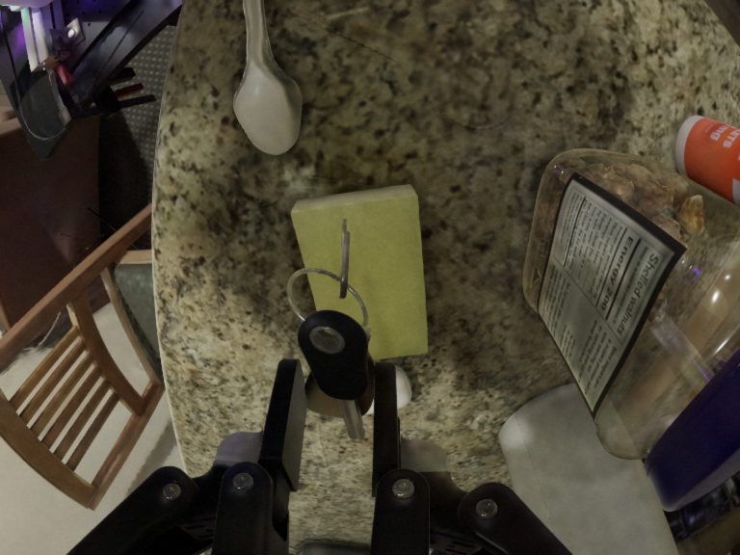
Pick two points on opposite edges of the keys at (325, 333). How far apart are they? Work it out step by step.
Physical size: about 2.0 cm
Endpoints: (297, 339), (368, 326)
Size in pixels = sqrt((368 - 297)^2 + (339 - 326)^2) = 72 px
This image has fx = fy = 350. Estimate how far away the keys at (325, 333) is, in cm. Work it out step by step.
Distance = focal length * physical size / size in pixels = 350 * 2.0 / 72 = 9.7 cm
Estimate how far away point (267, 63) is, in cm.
14.7
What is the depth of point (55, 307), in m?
0.48
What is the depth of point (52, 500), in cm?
50.6
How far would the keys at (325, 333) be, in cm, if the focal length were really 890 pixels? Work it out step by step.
Distance = focal length * physical size / size in pixels = 890 * 2.0 / 72 = 24.7 cm
